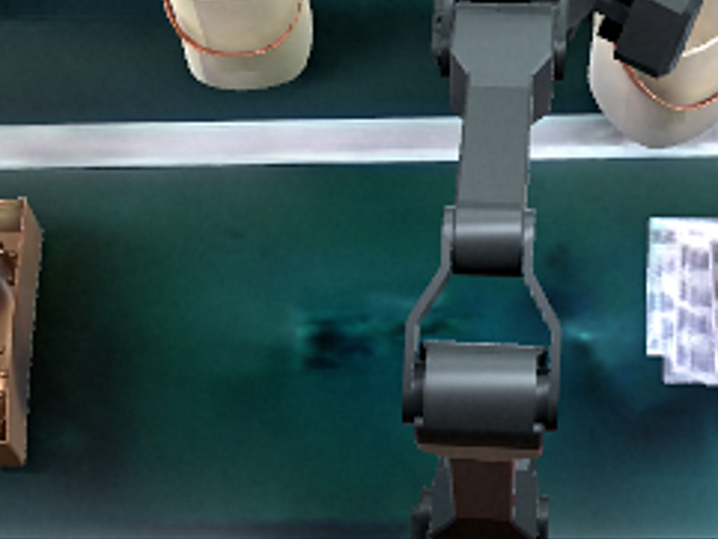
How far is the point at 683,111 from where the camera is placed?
150.0 centimetres

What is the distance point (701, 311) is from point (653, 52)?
23.8 cm

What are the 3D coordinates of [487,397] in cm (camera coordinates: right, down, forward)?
(6.7, 6.8, 105.1)

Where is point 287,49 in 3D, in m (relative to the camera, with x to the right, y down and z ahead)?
(-0.056, -0.172, 1.554)

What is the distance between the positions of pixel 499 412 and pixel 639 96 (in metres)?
0.501

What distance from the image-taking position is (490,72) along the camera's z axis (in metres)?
1.175

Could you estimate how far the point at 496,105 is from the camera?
115.3 cm

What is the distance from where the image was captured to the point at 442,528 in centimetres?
127.8

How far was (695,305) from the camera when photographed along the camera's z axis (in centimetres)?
149.4

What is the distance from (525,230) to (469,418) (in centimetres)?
10.5

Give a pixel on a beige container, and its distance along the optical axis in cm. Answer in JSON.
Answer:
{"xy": [224, 16], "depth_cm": 149.1}

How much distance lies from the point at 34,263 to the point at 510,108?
1.682ft

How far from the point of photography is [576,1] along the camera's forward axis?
1320 millimetres

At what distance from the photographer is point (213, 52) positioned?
1528mm

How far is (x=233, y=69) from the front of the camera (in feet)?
5.135
